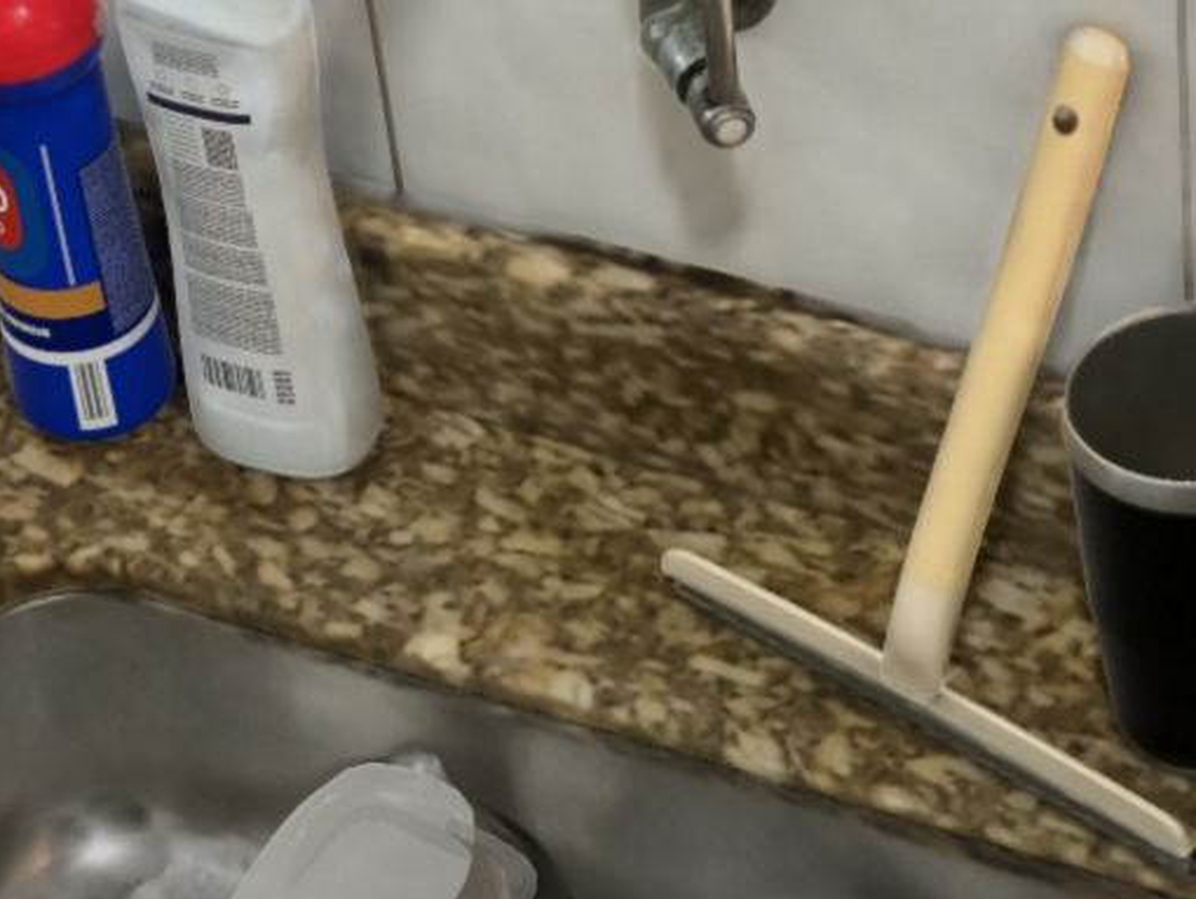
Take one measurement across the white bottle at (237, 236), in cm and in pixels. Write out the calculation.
Physical size ~ 6.5 cm
Endpoints: (171, 248), (337, 218)
Size in pixels = sqrt((337 - 171)**2 + (248 - 218)**2) = 169 px
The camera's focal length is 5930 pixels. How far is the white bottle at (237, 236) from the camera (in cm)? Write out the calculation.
Distance = focal length * physical size / size in pixels = 5930 * 6.5 / 169 = 228.1 cm
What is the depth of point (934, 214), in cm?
218.5
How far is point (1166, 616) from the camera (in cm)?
210.3
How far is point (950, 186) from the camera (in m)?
2.17
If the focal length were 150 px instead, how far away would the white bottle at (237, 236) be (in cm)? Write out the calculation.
Distance = focal length * physical size / size in pixels = 150 * 6.5 / 169 = 5.8 cm
